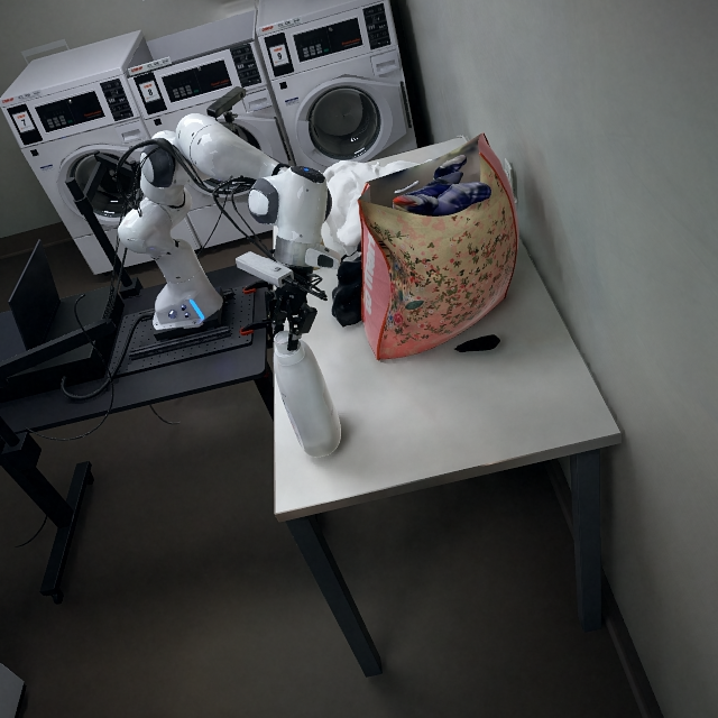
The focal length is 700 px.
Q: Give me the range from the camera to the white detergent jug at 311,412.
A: 1.48 m.
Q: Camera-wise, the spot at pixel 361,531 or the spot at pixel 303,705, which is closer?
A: The spot at pixel 303,705.
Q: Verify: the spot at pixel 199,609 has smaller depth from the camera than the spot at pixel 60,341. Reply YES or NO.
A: NO.
